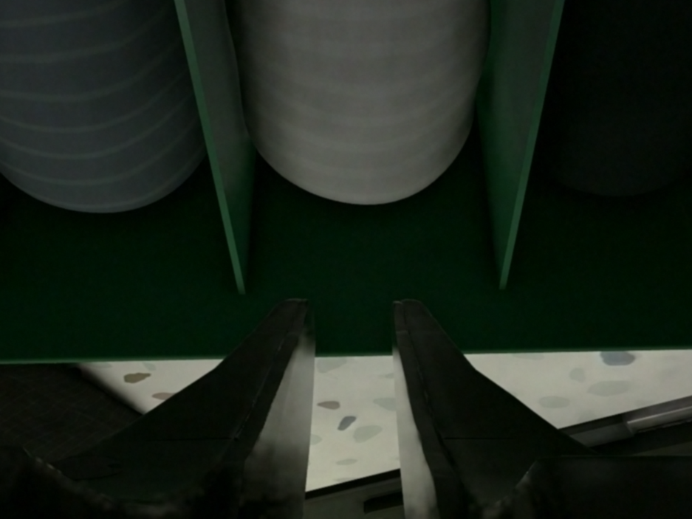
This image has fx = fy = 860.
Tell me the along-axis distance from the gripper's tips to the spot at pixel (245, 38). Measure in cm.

The spot at pixel (245, 38): 5.5 cm.

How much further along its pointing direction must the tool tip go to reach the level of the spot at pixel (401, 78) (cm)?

Close to 4.6 cm.

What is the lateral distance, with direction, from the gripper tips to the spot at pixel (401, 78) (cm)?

Around 1.0 cm to the right.

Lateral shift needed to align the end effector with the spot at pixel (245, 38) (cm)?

Estimate: 2.0 cm to the left.

